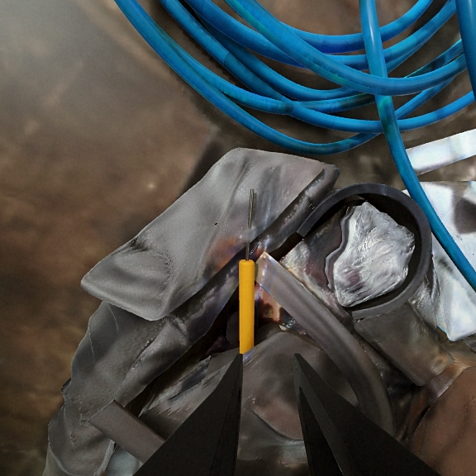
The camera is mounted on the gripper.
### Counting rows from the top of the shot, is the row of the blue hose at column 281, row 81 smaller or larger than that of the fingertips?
Smaller

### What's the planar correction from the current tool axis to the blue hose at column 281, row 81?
1.3 centimeters right / 17.9 centimeters up

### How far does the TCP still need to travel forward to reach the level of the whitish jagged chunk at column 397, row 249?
6.3 centimeters

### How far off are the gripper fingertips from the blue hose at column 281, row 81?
19.5 centimeters

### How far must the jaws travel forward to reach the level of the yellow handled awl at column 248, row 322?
3.8 centimeters

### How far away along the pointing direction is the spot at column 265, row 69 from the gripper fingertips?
7.2 centimeters

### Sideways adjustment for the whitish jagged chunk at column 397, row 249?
11.1 centimeters right

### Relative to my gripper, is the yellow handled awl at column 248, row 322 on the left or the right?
Left

